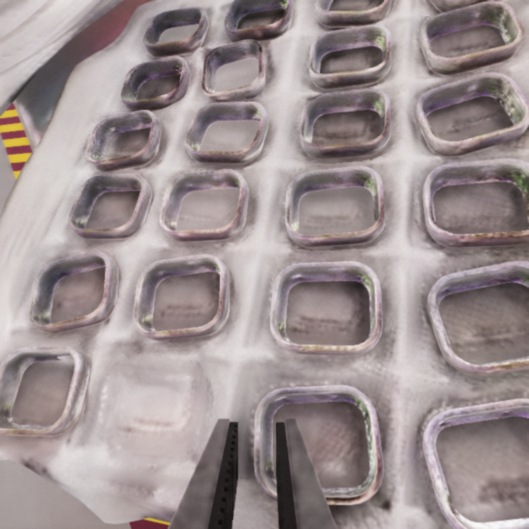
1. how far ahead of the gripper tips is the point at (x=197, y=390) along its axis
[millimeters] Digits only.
46
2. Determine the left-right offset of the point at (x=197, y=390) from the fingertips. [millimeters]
left: 29
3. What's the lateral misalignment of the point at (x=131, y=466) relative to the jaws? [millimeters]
left: 56
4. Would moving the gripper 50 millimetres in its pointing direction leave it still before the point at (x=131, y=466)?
No
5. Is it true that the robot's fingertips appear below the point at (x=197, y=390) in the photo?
Yes
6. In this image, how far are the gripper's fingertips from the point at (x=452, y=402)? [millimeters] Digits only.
77
